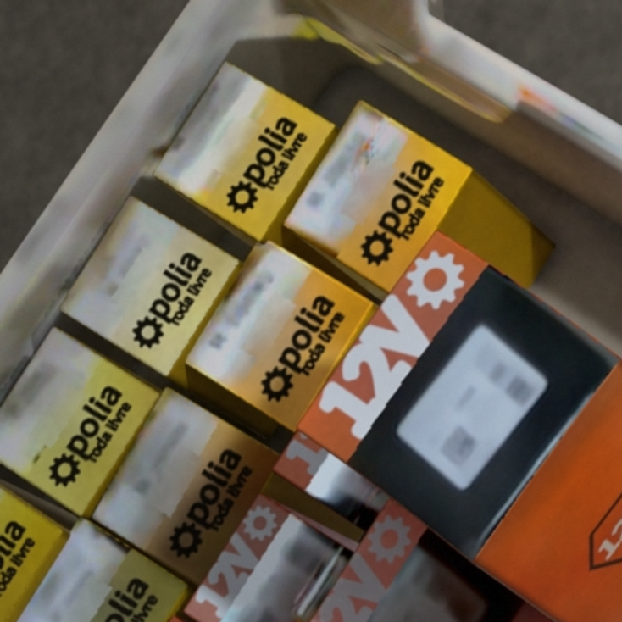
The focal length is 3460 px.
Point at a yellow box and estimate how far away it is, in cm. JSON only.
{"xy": [156, 313], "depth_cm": 122.0}
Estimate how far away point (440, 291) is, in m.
1.071
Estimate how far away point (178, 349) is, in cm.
121.3
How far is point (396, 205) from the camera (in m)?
1.200
